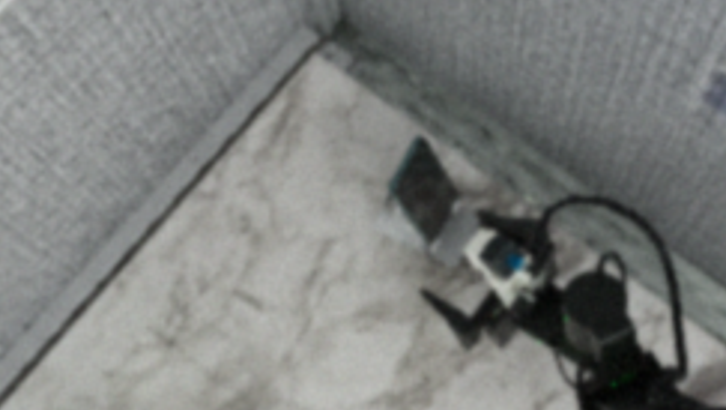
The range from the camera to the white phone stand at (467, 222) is one hundred fifteen centimetres.
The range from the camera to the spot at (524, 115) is one hundred fifteen centimetres.
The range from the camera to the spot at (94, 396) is one hundred thirteen centimetres.
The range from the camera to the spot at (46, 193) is one hundred six centimetres.
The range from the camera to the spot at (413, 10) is one hundred thirteen centimetres.
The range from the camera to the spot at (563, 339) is ninety-four centimetres.
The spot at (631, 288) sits one hundred eleven centimetres from the camera.
